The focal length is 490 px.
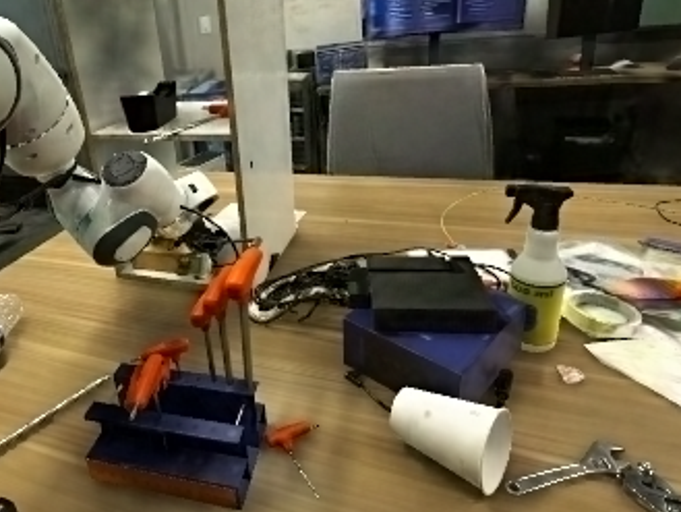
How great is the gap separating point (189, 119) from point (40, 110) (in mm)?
457

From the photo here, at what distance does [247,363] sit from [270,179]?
0.47 meters

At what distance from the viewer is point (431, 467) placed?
0.62 m

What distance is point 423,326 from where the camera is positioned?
69.6cm

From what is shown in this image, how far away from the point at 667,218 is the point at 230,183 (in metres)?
1.06

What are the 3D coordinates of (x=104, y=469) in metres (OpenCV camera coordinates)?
(-0.284, 0.250, 0.545)

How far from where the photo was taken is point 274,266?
101.5cm

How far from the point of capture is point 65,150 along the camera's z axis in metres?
0.49

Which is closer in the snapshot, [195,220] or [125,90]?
[195,220]

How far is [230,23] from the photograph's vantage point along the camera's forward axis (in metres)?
0.69

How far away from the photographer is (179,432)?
20.66 inches

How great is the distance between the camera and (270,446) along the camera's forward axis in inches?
24.22

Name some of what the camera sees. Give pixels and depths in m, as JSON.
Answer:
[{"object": "white papers", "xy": [665, 363], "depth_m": 0.795}, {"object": "silver wrench", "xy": [537, 481], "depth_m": 0.608}, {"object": "blue hex key stand", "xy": [205, 467], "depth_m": 0.546}]

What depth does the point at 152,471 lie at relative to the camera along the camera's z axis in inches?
21.10

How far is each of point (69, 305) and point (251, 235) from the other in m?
0.39

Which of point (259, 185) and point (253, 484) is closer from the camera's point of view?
point (253, 484)

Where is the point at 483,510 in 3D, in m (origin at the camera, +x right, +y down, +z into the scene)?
(0.131, 0.259, 0.578)

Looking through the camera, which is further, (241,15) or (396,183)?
(396,183)
